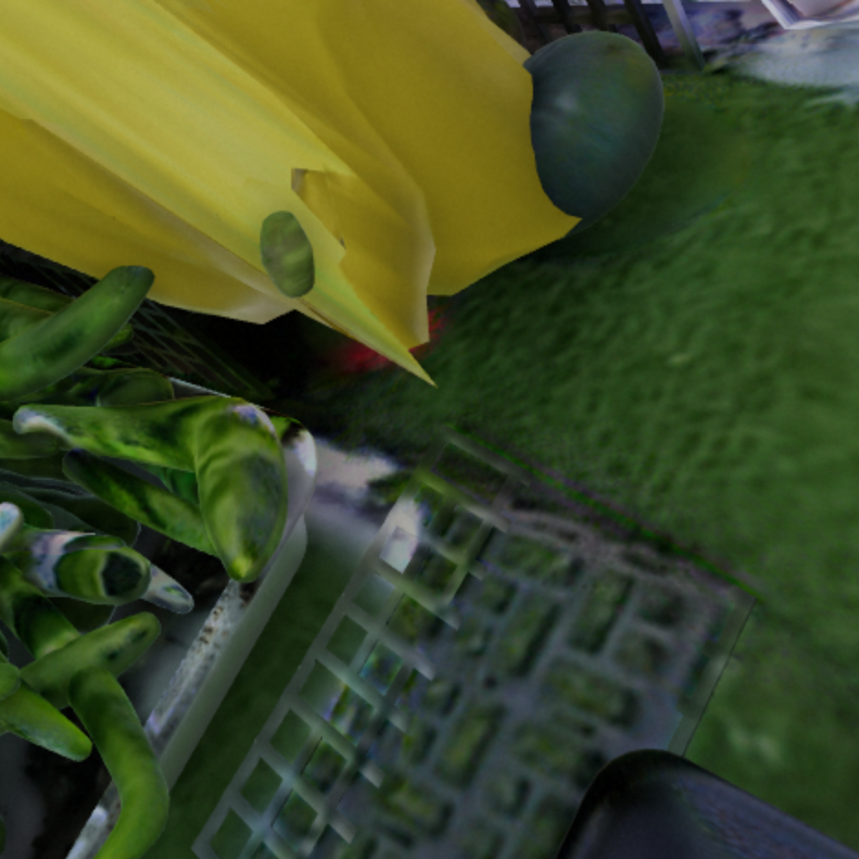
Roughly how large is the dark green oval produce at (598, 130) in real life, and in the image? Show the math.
Real size ≈ 8.3 cm
Endpoints: (587, 31), (608, 212)
Size in the image = √((608 - 587)² + (212 - 31)²) = 182 px
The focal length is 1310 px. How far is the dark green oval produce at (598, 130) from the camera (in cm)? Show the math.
Depth = focal length × real size / size in the image = 1310 × 8.3 / 182 = 59.7 cm
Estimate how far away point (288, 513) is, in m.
0.519
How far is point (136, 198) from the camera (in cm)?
48.6
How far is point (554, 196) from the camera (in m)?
0.566
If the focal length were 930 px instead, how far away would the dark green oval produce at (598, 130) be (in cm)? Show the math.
Depth = focal length × real size / size in the image = 930 × 8.3 / 182 = 42.4 cm
